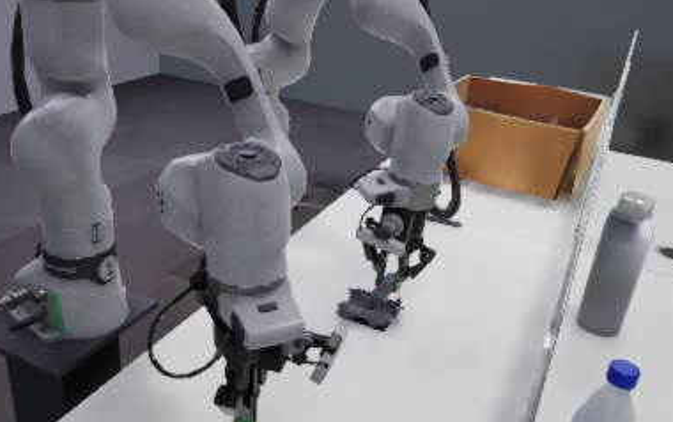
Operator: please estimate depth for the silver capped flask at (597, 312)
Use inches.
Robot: 46.1 inches
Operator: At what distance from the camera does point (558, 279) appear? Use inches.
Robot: 53.9 inches
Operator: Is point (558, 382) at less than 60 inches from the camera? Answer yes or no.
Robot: yes
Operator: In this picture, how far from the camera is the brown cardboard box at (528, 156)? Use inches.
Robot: 68.2 inches
